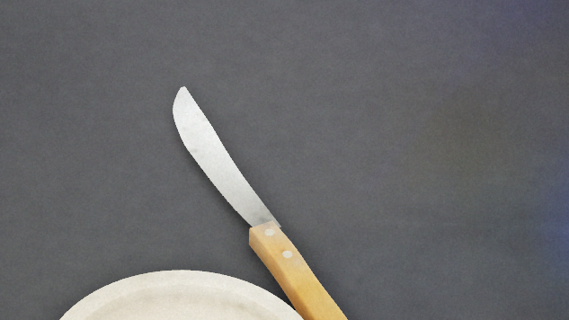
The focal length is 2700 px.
<question>Along the viewing direction, how far away is the knife at pixel 305,283, in m? A rough figure will do. Tell me briefly.</question>
<answer>Looks like 1.3 m.</answer>
<question>What distance separates the knife at pixel 305,283 from the spot at 260,48, in m? A rough figure will do. Answer in a sentence.</question>
<answer>They're about 0.2 m apart.</answer>
<question>What depth does the camera see the spot at 260,48 at, in m? A rough figure will do. Tell me briefly.</question>
<answer>Roughly 1.4 m.</answer>
<question>The spot at 157,311 — depth, in m? A rough figure will do. Answer in a sentence.</question>
<answer>It's 1.2 m away.</answer>
<question>Report the depth value at the spot at 488,228. Give it in m. A rough figure will do. Answer in a sentence.</question>
<answer>The depth is 1.3 m.</answer>
<question>please estimate depth for the spot at 262,201
Give it in m. A rough figure will do. Answer in a sentence.</question>
<answer>It's about 1.3 m away.</answer>
<question>Check whether the distance from the camera to the spot at 43,183 exceeds 2 m.</question>
<answer>No.</answer>
<question>Tell me the distance between the camera and the spot at 254,15. Give it in m. A rough figure will do. Tell me briefly.</question>
<answer>Around 1.4 m.</answer>
